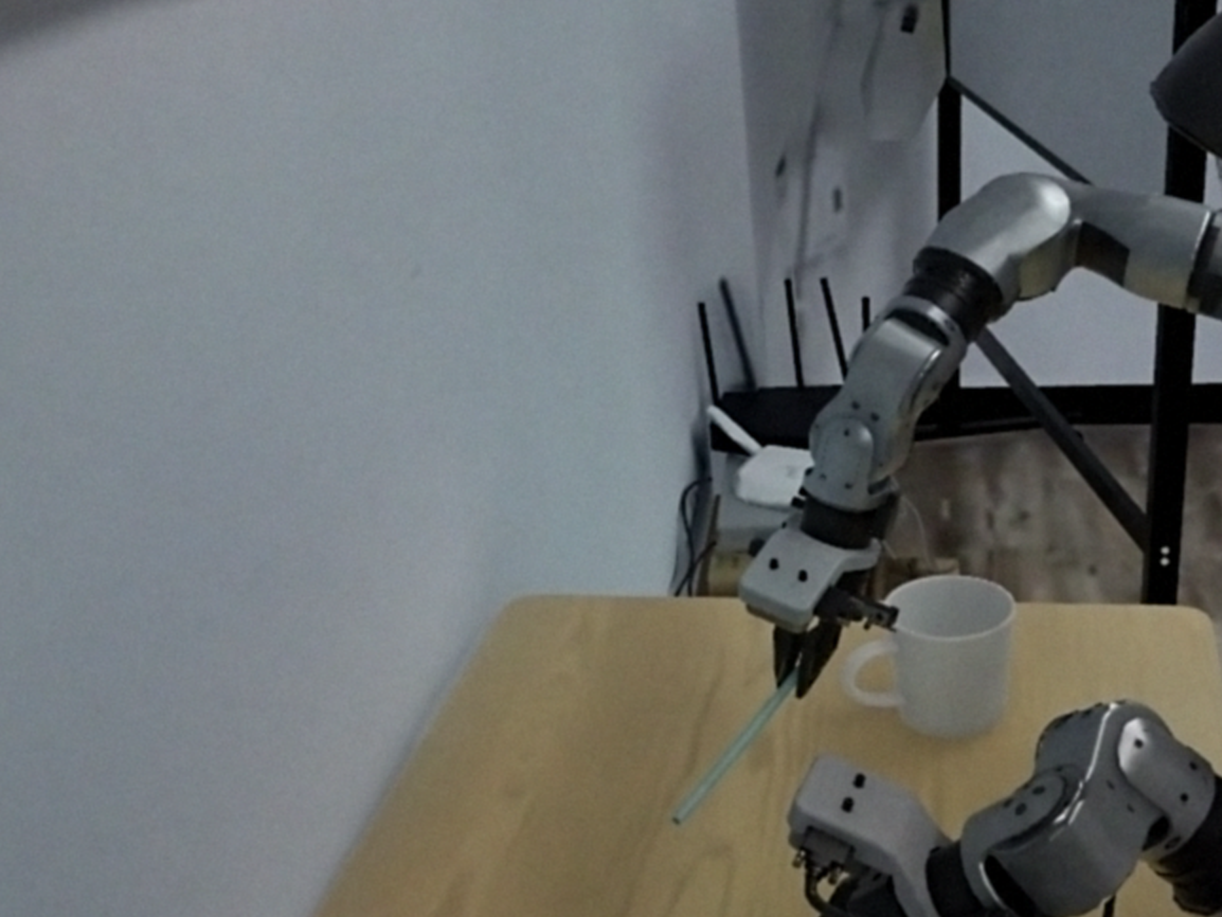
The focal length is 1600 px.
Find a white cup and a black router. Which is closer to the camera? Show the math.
White cup: at (952, 656), depth ≈ 114.8 cm
Black router: at (783, 419), depth ≈ 256.6 cm
Depths: 114.8 < 256.6
Closer: white cup
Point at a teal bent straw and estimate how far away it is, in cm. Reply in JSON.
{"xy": [675, 817], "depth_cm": 97.7}
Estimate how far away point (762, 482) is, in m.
2.397
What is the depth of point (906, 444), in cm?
101.8
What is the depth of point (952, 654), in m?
1.147
